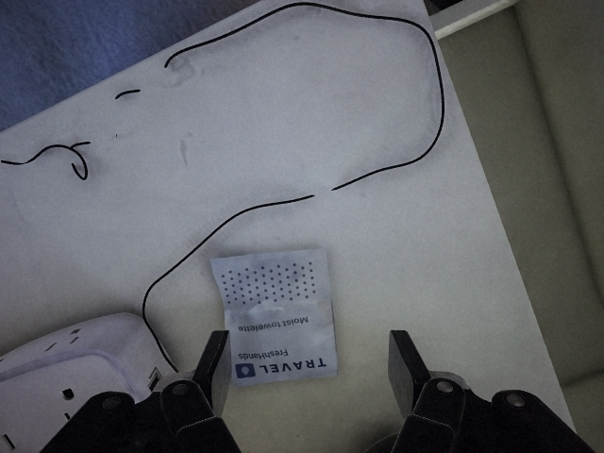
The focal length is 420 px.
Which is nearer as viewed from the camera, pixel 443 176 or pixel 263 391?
pixel 443 176

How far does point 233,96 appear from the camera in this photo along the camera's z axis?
0.670 ft

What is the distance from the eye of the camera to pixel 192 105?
8.06 inches

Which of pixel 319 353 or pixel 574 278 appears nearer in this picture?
pixel 319 353

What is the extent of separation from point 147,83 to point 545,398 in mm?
278

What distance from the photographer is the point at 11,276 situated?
224 mm

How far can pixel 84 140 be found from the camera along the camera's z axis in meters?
0.208

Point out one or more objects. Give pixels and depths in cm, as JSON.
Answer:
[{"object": "small wipe sachet", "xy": [278, 301], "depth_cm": 22.4}]

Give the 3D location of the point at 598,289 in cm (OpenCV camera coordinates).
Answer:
(30.1, 6.4, 42.6)

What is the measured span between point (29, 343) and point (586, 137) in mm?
418

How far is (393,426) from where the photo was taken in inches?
9.77

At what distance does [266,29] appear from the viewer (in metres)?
0.197

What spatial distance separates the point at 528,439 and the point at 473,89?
0.337 meters

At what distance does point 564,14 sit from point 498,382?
0.267 meters

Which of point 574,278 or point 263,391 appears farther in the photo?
point 574,278

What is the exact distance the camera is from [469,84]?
377mm

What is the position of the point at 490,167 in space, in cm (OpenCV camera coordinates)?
(17.7, -5.5, 39.6)

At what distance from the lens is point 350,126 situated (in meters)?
0.208
